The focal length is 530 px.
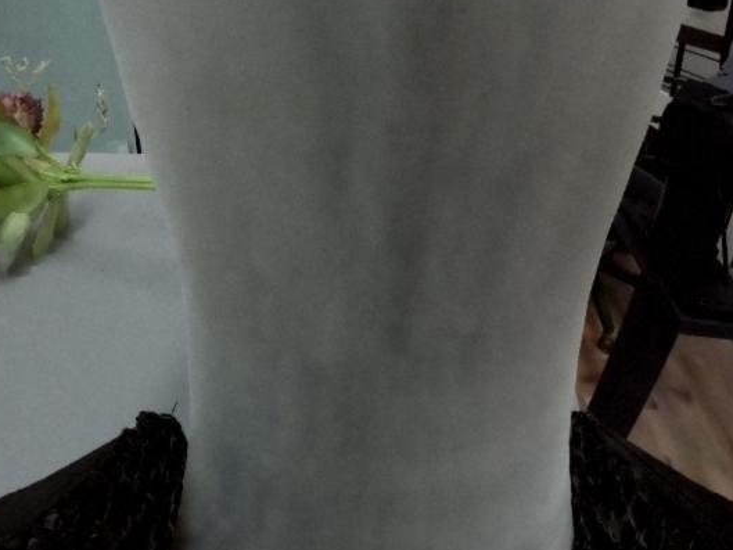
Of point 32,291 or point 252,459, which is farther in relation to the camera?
point 32,291

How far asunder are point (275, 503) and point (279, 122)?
0.129 feet

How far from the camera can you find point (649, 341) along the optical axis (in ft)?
1.465

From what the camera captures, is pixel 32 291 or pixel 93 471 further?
pixel 32 291

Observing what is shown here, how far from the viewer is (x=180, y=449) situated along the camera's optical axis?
0.094 meters

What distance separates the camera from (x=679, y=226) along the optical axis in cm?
38.4

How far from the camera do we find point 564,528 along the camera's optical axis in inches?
2.69

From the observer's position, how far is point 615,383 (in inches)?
18.97

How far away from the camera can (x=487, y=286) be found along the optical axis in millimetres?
38

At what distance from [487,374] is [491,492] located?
0.052 feet

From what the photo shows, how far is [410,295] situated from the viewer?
38 millimetres

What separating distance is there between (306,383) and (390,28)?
0.029 meters

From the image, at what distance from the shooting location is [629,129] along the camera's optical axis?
0.035 meters

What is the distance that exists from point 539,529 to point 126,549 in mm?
66

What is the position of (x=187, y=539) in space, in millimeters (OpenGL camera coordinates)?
(-27, -40, -71)

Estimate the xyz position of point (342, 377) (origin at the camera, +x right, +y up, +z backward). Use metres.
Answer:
(-0.002, -0.008, -0.042)

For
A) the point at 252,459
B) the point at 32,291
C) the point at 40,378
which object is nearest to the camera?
the point at 252,459

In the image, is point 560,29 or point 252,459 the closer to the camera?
point 560,29

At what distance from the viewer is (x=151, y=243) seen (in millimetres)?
404

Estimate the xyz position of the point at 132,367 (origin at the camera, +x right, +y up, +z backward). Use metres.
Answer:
(-0.134, -0.052, -0.280)

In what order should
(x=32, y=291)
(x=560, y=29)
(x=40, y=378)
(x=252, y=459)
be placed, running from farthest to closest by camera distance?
1. (x=32, y=291)
2. (x=40, y=378)
3. (x=252, y=459)
4. (x=560, y=29)

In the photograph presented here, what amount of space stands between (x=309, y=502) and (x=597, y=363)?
159.1 centimetres
